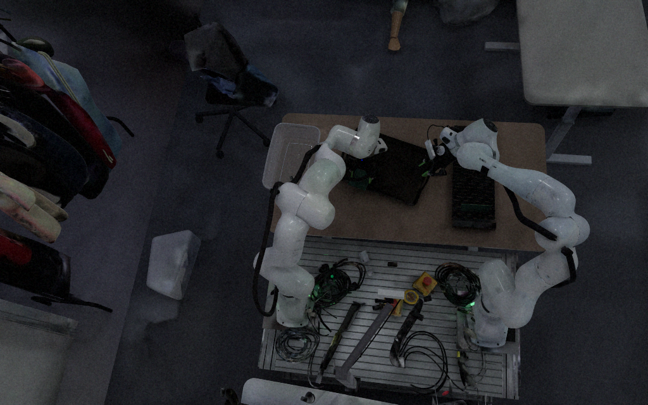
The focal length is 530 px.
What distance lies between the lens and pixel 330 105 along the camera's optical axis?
359.8 centimetres

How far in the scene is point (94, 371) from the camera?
10.192ft

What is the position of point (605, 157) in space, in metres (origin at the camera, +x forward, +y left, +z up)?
(3.279, -1.725, 0.277)

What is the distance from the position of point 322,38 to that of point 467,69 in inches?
40.68

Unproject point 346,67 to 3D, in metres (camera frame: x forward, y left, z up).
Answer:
(3.697, -0.155, 0.934)

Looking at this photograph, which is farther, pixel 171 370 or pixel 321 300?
pixel 171 370

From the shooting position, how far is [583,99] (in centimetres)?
245.5

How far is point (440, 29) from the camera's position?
147.09 inches

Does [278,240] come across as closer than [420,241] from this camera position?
Yes

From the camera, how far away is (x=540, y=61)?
2548 mm

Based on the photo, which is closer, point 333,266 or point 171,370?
point 333,266

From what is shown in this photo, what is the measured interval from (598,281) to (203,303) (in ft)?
7.486

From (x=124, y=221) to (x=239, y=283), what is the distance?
0.879 m

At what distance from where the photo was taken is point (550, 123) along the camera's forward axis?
3.395 meters

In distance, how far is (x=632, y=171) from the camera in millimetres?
3230

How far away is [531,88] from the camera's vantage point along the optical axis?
2.501 meters

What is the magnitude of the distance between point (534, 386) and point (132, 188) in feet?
8.841

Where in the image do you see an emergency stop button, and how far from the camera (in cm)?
(426,282), 225.6 cm
